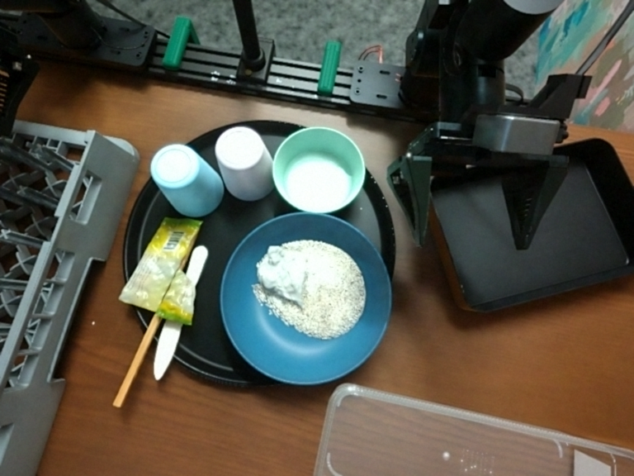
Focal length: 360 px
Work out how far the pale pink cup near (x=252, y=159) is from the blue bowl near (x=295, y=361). about 25.0 cm
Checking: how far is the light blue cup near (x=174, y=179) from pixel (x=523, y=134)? about 35.0 cm
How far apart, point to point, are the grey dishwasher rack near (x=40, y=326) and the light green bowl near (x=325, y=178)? about 38.7 cm
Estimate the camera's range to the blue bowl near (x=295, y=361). about 43.6 cm
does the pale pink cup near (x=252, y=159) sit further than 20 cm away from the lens yep
